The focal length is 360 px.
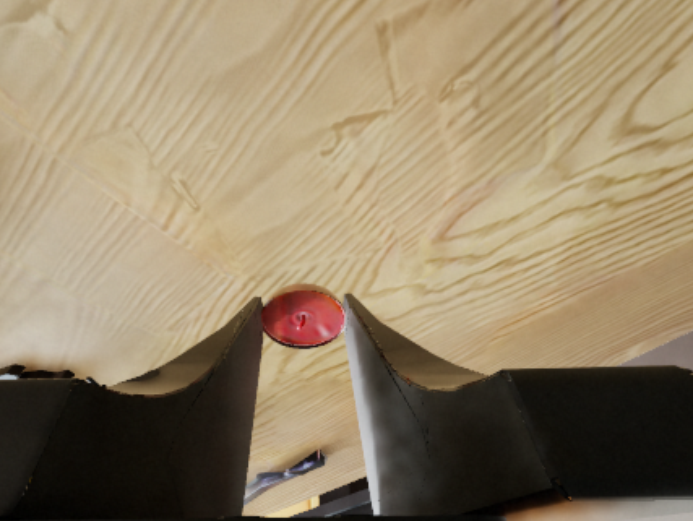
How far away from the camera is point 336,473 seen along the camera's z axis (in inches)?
14.81

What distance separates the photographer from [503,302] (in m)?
0.24

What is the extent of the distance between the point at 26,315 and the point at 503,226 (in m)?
0.30

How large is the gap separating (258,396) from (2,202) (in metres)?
0.22

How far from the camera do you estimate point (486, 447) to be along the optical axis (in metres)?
0.04

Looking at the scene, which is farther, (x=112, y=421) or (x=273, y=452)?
(x=273, y=452)

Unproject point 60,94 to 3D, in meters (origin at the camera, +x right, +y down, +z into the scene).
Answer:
(-0.128, -0.074, 0.141)

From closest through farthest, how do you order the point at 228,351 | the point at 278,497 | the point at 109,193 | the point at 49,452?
1. the point at 49,452
2. the point at 228,351
3. the point at 109,193
4. the point at 278,497

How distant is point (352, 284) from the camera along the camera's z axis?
224 millimetres

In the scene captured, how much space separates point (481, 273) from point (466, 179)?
0.07 metres

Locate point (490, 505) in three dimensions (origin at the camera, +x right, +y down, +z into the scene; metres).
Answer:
(0.014, 0.026, 0.041)

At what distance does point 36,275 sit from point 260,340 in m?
0.17

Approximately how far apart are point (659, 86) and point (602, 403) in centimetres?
19.7

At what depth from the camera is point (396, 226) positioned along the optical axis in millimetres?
202

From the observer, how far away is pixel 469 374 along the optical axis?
2.88 inches

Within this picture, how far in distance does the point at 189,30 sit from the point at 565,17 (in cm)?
15.0

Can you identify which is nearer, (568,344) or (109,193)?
(109,193)

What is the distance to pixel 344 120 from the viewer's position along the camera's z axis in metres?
0.16

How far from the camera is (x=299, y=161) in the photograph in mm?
173

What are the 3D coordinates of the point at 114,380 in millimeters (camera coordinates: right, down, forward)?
(-185, 94, 261)

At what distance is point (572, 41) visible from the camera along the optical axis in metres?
0.16

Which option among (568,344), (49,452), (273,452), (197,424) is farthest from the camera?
(273,452)

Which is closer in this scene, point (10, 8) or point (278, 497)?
point (10, 8)
